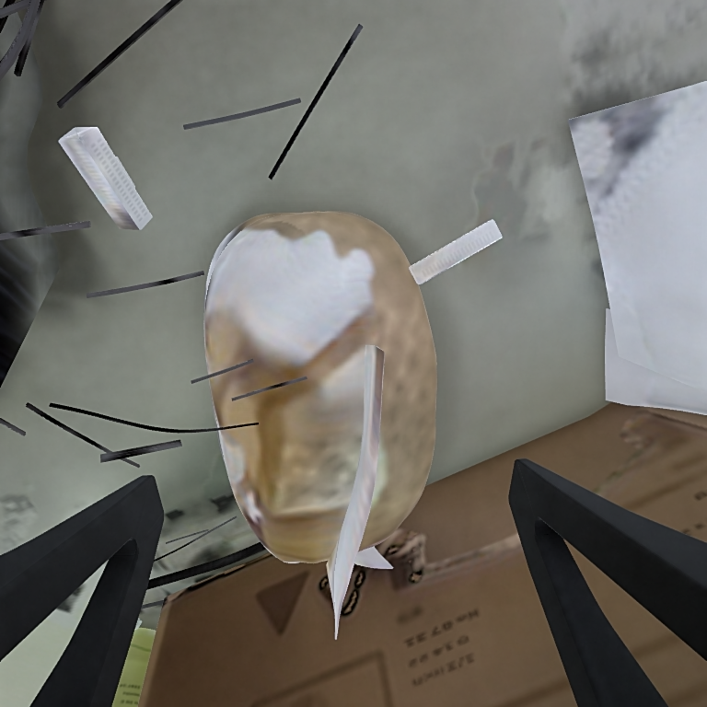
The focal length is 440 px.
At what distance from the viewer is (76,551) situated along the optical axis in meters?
0.08

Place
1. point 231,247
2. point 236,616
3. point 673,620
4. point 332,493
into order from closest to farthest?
point 673,620 < point 231,247 < point 332,493 < point 236,616

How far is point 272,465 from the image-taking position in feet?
0.59

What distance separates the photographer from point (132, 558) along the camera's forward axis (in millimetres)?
97

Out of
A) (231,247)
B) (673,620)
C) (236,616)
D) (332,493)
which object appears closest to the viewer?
(673,620)

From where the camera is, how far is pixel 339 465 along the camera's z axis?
0.18 metres

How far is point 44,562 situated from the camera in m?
0.07

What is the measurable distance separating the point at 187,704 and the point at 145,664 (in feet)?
0.24

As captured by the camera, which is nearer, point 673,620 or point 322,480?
point 673,620

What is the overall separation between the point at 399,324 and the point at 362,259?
0.03 meters

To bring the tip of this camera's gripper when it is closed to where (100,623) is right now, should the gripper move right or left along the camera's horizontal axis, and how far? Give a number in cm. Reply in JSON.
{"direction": "left", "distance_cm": 4.7}

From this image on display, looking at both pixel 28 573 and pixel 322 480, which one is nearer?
pixel 28 573

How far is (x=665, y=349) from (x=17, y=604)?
256 millimetres

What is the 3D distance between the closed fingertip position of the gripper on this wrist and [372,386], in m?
0.05

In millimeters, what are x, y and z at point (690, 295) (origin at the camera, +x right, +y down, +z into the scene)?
(151, -26, 198)

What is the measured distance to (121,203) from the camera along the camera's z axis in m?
0.09

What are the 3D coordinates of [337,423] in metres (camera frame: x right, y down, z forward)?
(-0.006, 0.028, 0.174)

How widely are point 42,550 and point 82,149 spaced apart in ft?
0.24

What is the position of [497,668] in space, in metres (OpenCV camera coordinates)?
(0.057, 0.124, 0.174)

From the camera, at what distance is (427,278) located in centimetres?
13.9

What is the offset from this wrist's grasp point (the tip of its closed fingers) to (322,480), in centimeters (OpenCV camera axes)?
(-0.9, 1.9, 7.1)

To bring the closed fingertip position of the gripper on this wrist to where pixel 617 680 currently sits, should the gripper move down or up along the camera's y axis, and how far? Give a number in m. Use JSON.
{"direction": "down", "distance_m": 0.027}

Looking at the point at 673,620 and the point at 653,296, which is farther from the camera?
the point at 653,296

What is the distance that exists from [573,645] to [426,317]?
12.5 cm

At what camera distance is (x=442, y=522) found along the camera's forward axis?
0.24m

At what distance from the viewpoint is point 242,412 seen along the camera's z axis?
0.588 feet

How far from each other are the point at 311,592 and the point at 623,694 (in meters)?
0.18
